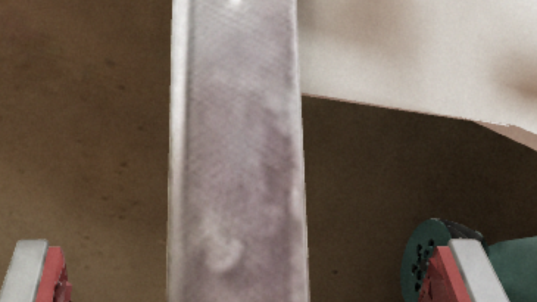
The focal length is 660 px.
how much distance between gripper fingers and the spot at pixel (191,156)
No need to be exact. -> roughly 0.02 metres
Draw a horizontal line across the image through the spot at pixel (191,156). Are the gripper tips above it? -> no
